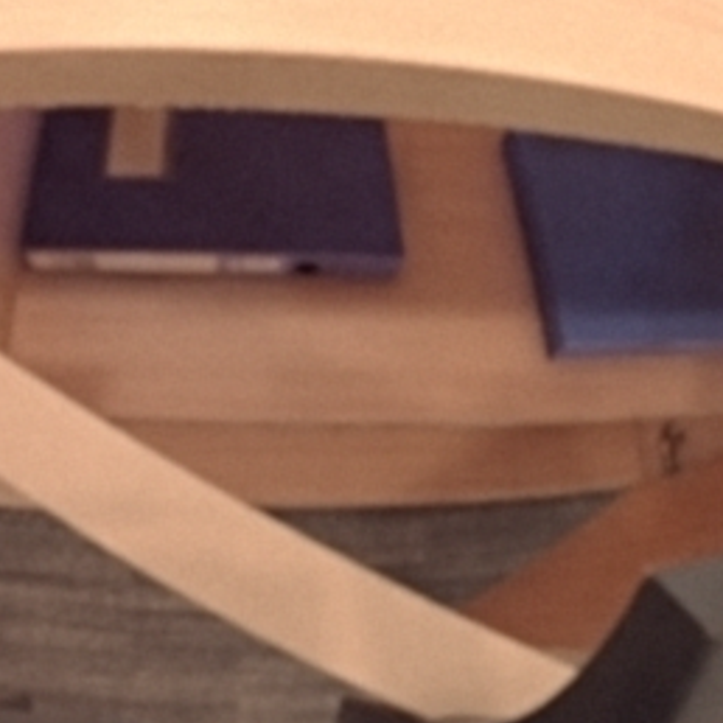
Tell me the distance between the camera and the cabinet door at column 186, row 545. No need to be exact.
approximately 0.11 meters
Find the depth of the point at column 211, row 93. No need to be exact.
approximately 0.13 meters
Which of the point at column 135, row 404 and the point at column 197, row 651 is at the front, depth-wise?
the point at column 135, row 404
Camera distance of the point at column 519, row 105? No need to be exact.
approximately 0.14 meters
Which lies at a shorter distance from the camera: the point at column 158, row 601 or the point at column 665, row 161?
the point at column 665, row 161
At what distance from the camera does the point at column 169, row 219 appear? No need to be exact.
approximately 0.51 meters
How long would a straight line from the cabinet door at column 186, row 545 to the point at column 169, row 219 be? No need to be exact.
approximately 0.45 meters
